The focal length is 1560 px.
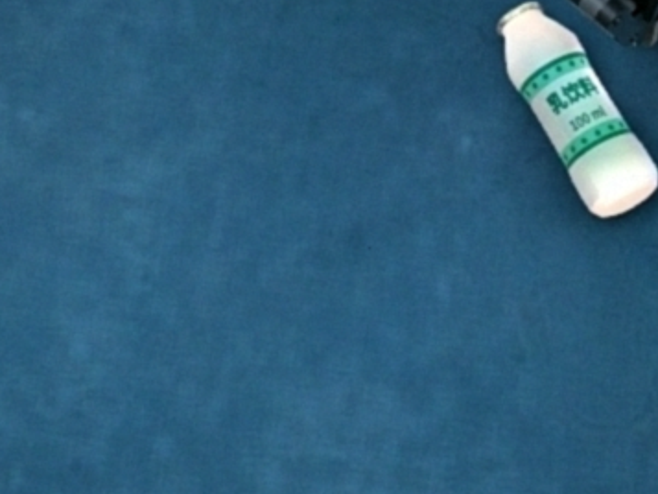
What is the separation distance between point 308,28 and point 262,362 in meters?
0.179

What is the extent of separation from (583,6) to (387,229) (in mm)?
170

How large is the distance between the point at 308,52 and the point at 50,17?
0.472 ft

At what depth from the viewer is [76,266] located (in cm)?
79.8

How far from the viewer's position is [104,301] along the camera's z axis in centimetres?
79.1

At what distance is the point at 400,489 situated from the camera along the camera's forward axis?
0.749 metres

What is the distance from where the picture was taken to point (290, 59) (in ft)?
2.675

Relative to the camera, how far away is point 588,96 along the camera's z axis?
753 mm

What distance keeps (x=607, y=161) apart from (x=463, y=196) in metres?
0.079

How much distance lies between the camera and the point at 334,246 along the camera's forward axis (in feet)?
2.576

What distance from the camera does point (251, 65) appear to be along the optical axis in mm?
817

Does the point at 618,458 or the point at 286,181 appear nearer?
the point at 618,458

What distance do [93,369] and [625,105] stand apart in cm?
29.8

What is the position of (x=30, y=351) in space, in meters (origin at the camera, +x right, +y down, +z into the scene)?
(-0.151, 0.053, 0.789)

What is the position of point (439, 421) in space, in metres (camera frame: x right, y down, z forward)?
(0.053, 0.083, 0.756)

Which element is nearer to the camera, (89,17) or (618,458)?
(618,458)

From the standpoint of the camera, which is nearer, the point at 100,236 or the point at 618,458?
the point at 618,458

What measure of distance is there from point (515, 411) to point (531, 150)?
0.132 meters

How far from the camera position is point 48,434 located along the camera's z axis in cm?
77.6

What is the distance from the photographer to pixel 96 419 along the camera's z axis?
0.775 metres

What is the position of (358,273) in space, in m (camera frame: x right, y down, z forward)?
(0.015, 0.013, 0.780)
